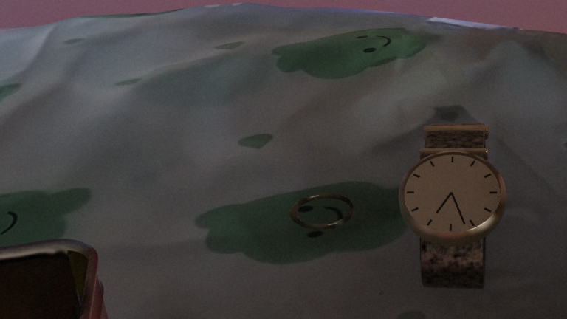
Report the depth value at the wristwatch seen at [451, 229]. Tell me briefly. That's 229 mm.
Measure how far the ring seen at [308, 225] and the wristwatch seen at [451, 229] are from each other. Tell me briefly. The distance is about 68 mm.
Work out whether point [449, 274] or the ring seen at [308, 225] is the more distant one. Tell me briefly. I think the ring seen at [308, 225].
